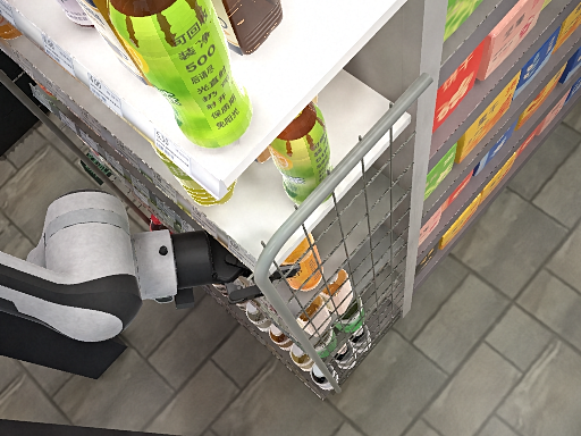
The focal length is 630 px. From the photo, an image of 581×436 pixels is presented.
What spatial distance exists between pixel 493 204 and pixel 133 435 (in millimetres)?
1333

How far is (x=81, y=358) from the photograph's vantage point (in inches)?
73.33

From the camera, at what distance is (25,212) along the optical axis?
2.301 m

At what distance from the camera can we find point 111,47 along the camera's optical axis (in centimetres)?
53.2

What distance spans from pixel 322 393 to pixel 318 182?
121.4 centimetres

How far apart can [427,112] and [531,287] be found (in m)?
1.304

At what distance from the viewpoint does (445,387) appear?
6.136ft

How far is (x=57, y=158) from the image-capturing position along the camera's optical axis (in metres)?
2.363

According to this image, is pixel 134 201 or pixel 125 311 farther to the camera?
pixel 134 201

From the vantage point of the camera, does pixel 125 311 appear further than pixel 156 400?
No

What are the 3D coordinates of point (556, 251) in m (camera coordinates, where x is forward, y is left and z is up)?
(1.961, -0.831, -0.105)

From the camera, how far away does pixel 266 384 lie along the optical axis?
6.408 feet

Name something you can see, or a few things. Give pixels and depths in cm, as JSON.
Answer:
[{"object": "green lemon tea bottle", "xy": [196, 73], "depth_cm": 42.9}]

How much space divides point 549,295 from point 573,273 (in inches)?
4.13

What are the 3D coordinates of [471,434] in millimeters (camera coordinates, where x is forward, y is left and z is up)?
(1815, -523, -625)

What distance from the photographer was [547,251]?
196.5 centimetres

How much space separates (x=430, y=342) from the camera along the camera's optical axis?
192.3 centimetres

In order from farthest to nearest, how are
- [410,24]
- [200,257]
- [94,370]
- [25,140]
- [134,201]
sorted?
[25,140], [134,201], [94,370], [200,257], [410,24]
